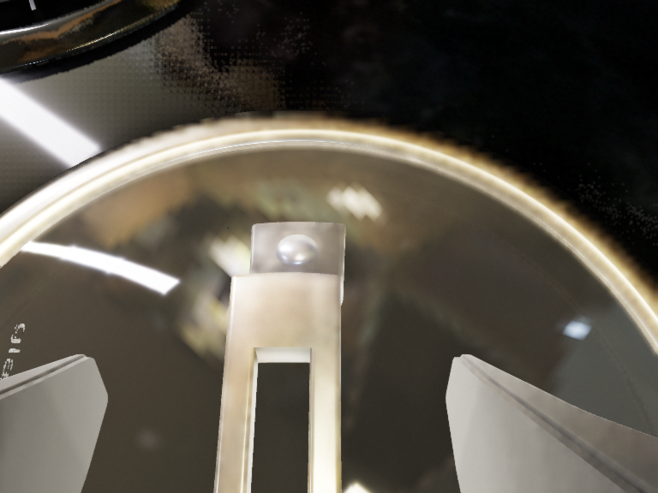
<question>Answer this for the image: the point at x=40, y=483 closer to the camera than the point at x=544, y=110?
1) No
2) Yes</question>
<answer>2) Yes</answer>
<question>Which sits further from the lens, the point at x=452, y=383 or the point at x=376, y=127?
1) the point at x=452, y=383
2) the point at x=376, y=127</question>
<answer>2) the point at x=376, y=127</answer>
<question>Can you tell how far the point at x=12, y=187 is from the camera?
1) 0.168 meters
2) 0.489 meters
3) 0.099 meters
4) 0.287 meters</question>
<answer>1) 0.168 meters</answer>
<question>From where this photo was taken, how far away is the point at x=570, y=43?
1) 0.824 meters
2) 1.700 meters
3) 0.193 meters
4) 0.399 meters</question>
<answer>3) 0.193 meters</answer>
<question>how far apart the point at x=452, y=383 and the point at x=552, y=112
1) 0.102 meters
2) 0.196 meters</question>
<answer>1) 0.102 meters</answer>
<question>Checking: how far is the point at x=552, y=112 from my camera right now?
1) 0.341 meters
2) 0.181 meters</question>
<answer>2) 0.181 meters</answer>
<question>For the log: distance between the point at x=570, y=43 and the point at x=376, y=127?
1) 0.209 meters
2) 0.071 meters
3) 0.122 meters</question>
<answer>2) 0.071 meters</answer>
